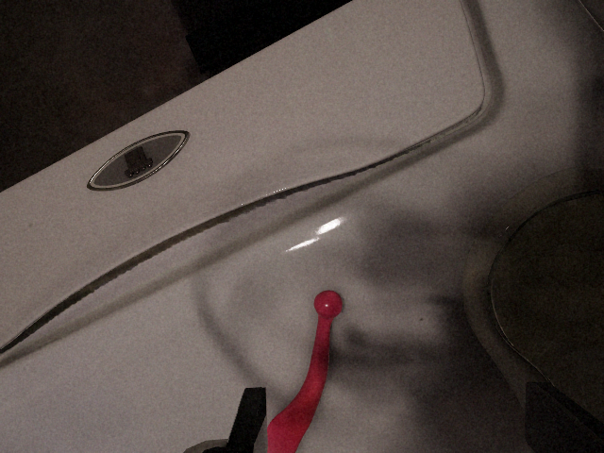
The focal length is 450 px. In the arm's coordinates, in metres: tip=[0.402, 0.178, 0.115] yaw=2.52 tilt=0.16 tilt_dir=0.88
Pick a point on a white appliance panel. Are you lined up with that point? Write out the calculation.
White appliance panel: pixel (360, 61)
Where the gripper would land: (348, 253)
Offset right in the picture ≈ 0.013 m
Offset up in the picture ≈ 0.133 m
Picture right, in the arm's axes = (cos(yaw), sin(yaw)) = (cos(2.52), sin(2.52)) = (-0.813, 0.582)
Picture up, in the arm's axes = (-sin(yaw), cos(yaw)) = (-0.582, -0.813)
Move = offset right × picture right + offset up × picture up = 0.013 × (-0.813, 0.582) + 0.133 × (-0.582, -0.813) = (-0.088, -0.101) m
Goal = tip + move = (0.402, 0.178) + (-0.088, -0.101) = (0.314, 0.077) m
Length of the move = √((-0.088)² + (-0.101)²) = 0.134 m
Lined up (within 0.02 m)? 0.134 ≥ 0.02, so no
